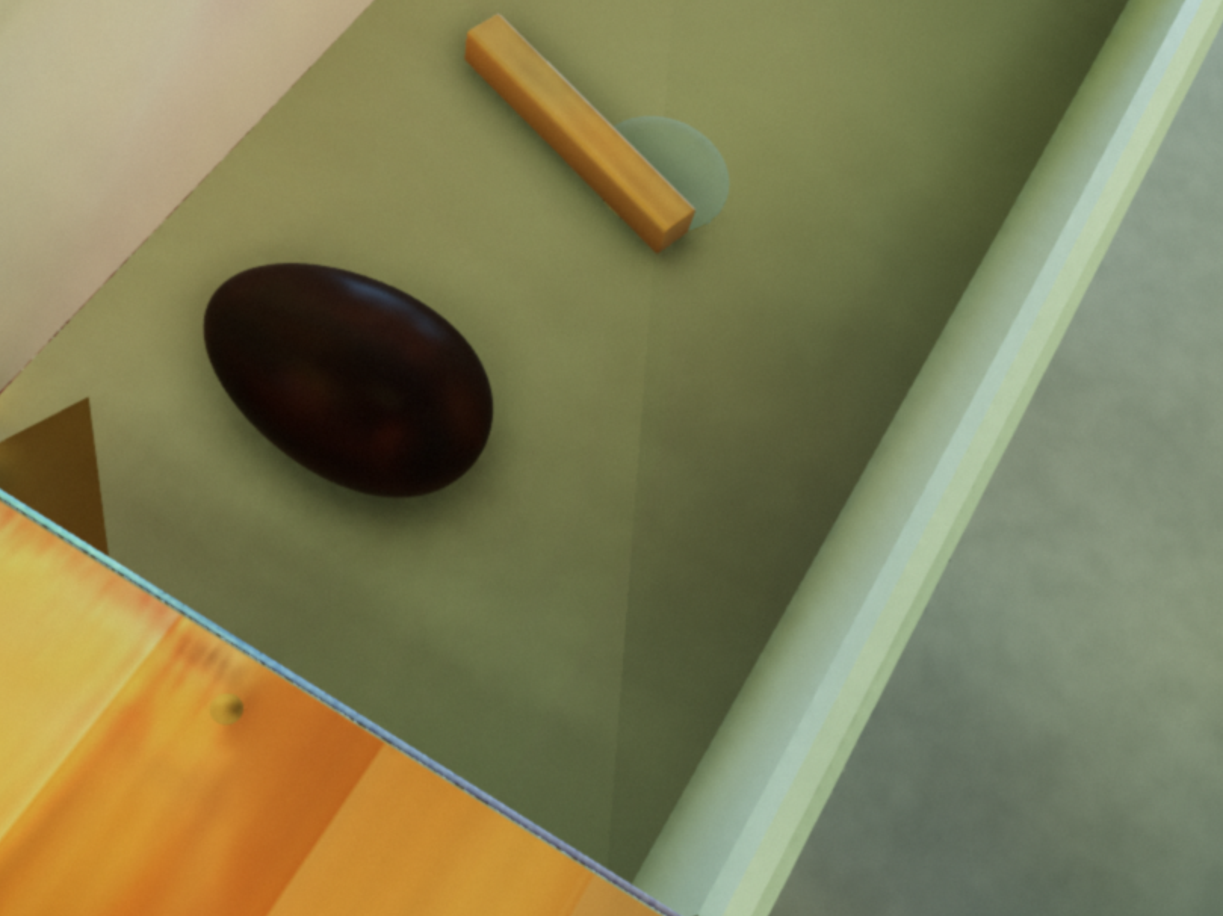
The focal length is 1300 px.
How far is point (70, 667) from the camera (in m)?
0.158
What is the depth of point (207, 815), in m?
0.155
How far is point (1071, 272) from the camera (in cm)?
21.0
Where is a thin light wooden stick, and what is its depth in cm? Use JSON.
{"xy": [522, 83], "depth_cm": 30.4}
